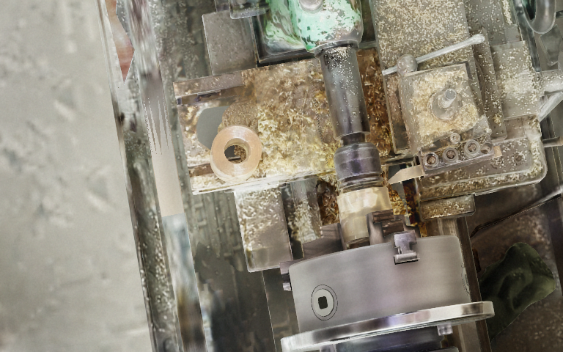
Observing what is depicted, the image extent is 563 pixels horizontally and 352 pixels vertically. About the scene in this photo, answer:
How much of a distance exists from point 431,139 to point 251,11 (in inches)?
9.94

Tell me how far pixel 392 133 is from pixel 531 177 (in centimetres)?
17.4

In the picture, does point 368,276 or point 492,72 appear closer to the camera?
point 368,276

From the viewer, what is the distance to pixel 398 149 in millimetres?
1673

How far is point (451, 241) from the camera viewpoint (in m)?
1.60

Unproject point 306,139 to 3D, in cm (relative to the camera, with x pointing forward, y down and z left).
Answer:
(172.6, -3.8, -2.5)

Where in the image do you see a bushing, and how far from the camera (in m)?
(225, 172), 1.676 m

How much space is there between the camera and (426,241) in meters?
1.57

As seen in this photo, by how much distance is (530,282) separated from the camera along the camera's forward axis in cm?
195.4

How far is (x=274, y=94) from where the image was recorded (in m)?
1.73

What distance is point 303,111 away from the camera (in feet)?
5.67

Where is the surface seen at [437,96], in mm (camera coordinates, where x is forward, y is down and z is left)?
(1613, -77, -151)

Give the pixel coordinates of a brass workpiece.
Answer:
(376, 200)

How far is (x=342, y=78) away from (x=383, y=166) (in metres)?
0.16

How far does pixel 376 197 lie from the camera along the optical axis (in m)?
1.62

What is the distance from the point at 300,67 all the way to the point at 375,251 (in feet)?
0.87

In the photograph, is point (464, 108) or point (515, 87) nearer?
point (464, 108)

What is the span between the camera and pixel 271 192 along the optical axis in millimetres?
1761

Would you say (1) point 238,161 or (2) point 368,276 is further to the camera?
(1) point 238,161
